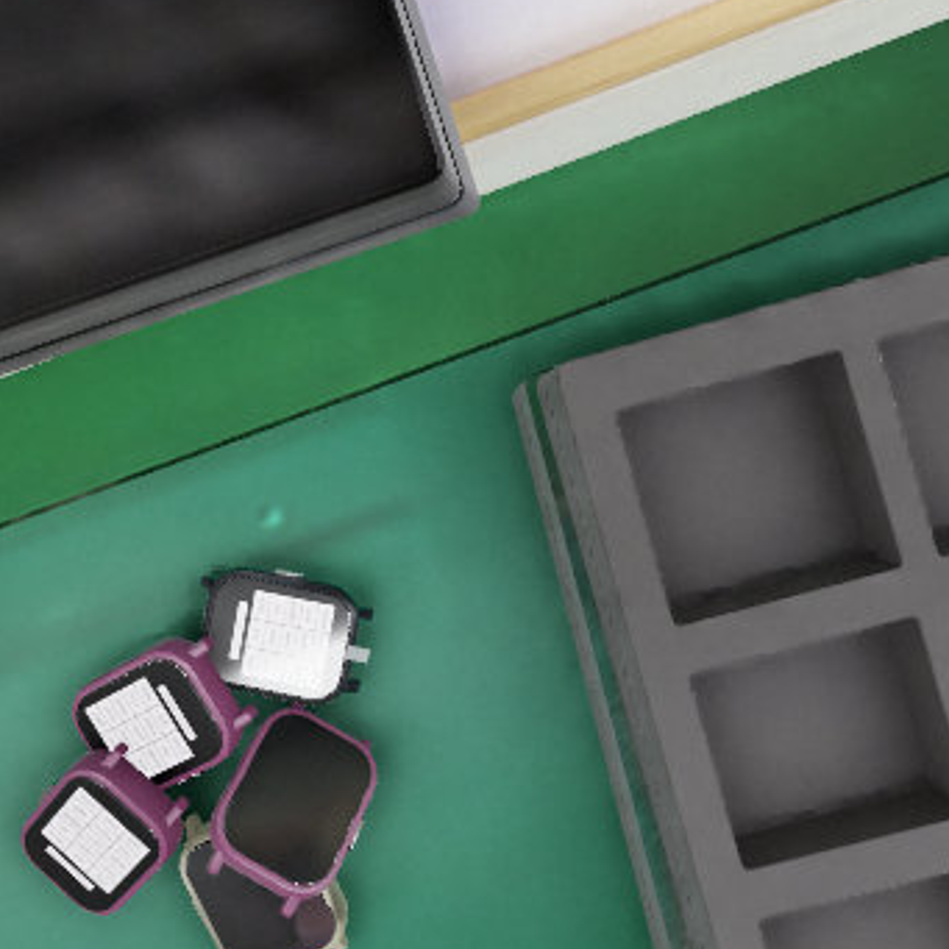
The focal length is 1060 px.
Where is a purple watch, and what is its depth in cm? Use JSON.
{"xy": [112, 852], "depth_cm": 32.1}
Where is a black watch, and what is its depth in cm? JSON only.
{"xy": [304, 633], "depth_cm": 33.0}
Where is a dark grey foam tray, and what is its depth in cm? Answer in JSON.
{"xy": [663, 942], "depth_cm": 31.2}
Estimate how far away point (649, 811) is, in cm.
30.1
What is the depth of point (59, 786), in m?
0.32
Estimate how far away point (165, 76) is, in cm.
6.7
